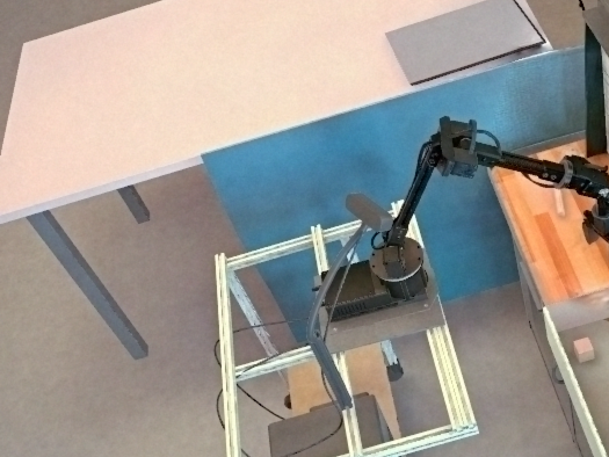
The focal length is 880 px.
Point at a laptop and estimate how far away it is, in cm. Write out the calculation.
Position in the image: (466, 28)
Edges: (397, 59), (528, 17)
Size in pixels = √((528 − 397)² + (59 − 17)²) = 138 px
Real size ≈ 30.5 cm
Depth = focal length × real size ÷ size in pixels = 880 × 30.5 ÷ 138 = 194.5 cm
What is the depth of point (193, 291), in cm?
261.9
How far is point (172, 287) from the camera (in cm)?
265.3
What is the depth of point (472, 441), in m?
2.078
